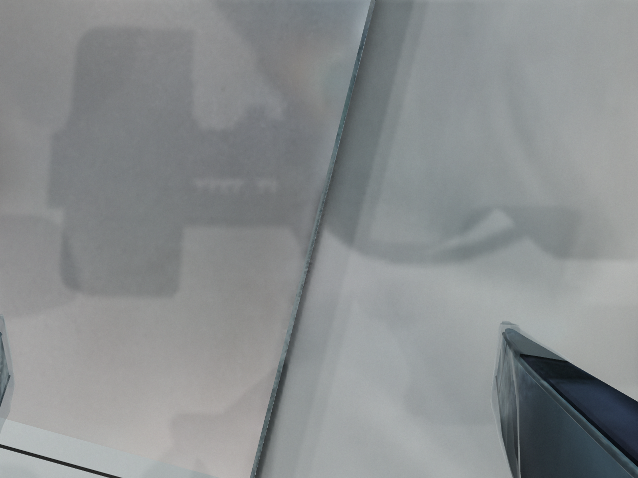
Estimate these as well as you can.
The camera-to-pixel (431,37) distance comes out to 19.7cm.
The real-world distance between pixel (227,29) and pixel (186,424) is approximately 11.0cm.
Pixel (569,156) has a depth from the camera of 19.6cm.
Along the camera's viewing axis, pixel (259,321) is 17.5cm out.
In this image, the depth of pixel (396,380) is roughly 19.6cm.
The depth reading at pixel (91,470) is 17.4cm.
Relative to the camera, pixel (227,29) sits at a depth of 17.6cm.
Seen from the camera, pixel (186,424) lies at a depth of 17.4cm.
